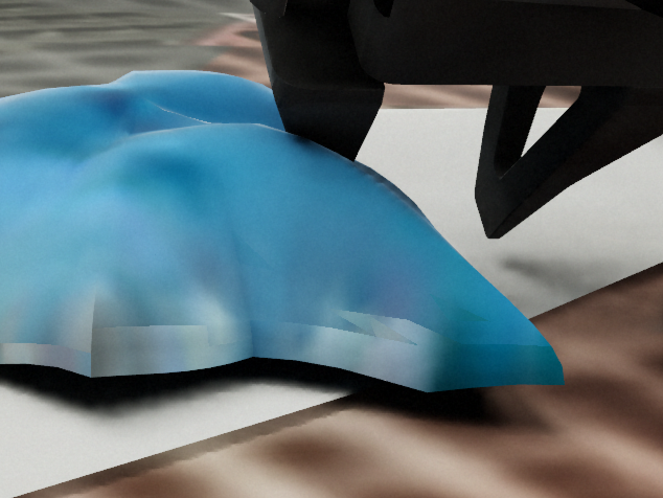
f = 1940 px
Q1. Tell me the distance between the camera and the point at (96, 223). Use a full sentence.
A1. The camera's distance to the point at (96, 223) comes out to 340 millimeters.

Q2. Give me the range from the camera to the point at (283, 134). Use a full sentence.
A2. The point at (283, 134) sits 364 millimeters from the camera.

Q3. Estimate the real-world distance between the point at (96, 223) and the blue cloth scrap at (150, 256). Use a full sentence.
A3. A string stretched from the point at (96, 223) to the blue cloth scrap at (150, 256) would measure 11 millimeters.

Q4. Estimate the camera's range to the point at (423, 232). Use a full sentence.
A4. Along the camera's viewing axis, the point at (423, 232) is 346 millimeters out.

